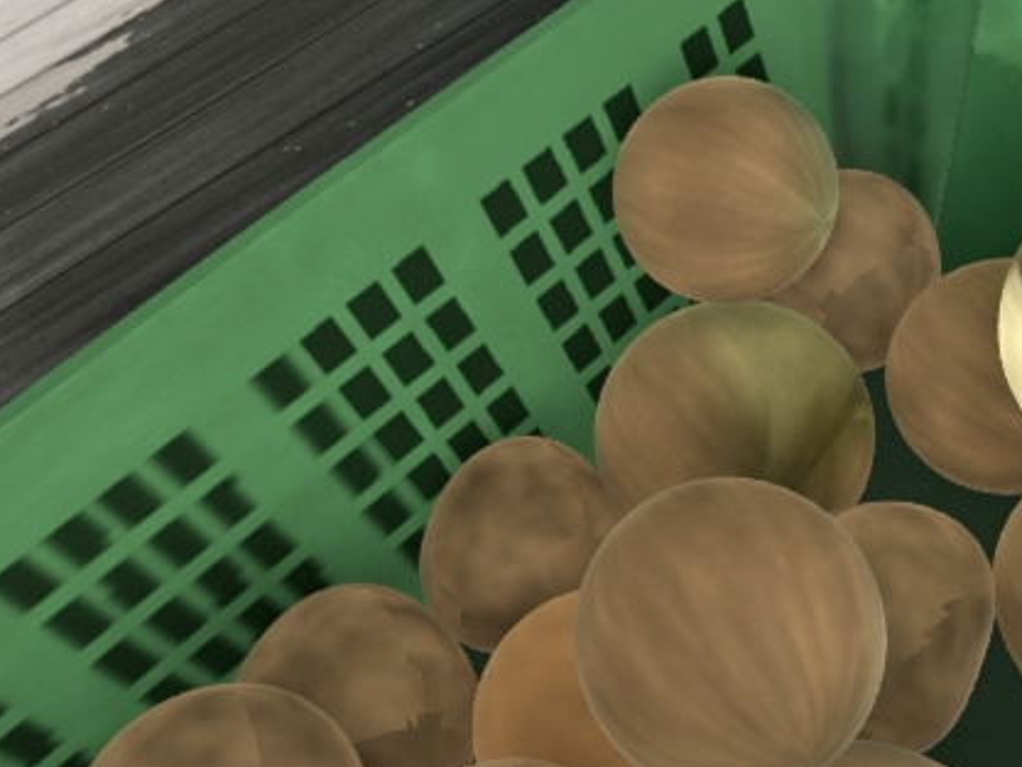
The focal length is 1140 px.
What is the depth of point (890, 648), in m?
0.405
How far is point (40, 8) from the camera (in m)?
1.073
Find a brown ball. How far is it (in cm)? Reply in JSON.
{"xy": [753, 594], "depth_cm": 33.4}
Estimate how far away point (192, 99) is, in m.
0.917
